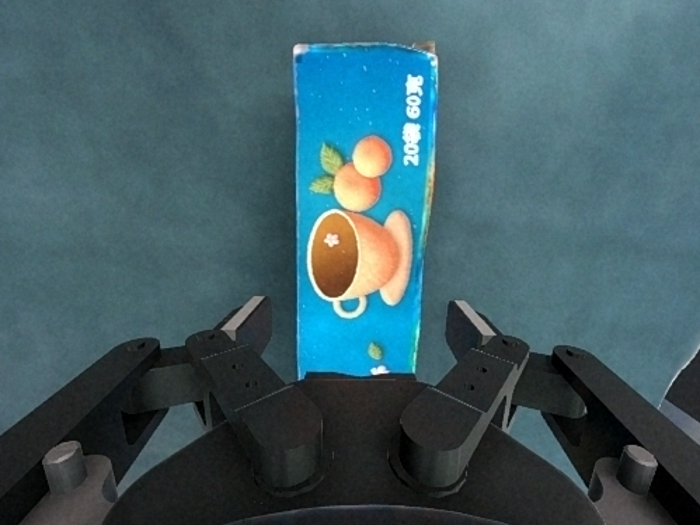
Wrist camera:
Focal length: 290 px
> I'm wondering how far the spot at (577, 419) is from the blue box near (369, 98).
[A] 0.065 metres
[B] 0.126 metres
B
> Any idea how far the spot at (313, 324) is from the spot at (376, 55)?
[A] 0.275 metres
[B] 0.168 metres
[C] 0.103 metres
C
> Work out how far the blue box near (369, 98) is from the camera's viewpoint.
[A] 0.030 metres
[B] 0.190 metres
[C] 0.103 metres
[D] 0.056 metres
C
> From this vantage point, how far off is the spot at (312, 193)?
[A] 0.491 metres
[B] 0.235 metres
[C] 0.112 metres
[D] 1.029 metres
C
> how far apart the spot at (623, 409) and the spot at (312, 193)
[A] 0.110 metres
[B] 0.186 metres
A
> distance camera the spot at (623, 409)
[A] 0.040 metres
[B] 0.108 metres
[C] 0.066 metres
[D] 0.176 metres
C
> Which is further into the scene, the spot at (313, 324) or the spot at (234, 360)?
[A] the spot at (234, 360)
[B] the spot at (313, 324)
B
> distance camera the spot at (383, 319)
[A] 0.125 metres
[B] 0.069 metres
A
